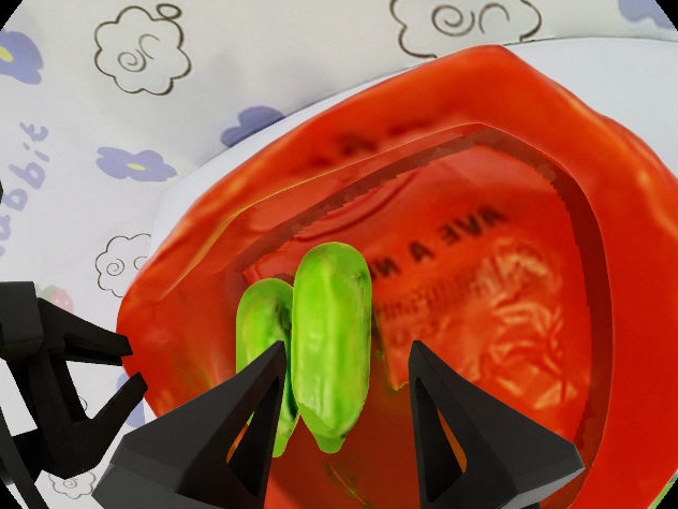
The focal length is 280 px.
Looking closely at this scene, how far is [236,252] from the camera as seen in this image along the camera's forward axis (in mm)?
134

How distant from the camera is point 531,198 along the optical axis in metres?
0.127

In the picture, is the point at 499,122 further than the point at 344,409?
No

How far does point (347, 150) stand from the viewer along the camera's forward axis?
0.079 m

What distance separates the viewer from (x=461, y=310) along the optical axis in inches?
5.56

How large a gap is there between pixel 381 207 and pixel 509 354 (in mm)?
116

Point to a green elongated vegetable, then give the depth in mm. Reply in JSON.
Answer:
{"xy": [323, 380], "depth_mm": 129}

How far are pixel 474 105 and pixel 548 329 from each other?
0.118m

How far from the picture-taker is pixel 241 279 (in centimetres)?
21.6

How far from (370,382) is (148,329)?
0.430ft

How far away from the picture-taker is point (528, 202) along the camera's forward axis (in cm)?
12.9

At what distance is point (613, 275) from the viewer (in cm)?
6.2

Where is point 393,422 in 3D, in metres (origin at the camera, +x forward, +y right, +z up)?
(0.147, 0.033, -0.102)

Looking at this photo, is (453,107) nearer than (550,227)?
Yes

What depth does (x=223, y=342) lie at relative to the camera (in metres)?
0.186

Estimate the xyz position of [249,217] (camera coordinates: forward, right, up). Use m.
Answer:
(0.115, -0.038, 0.016)

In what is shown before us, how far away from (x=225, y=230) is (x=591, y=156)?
0.136 m

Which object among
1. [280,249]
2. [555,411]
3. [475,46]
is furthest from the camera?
[280,249]
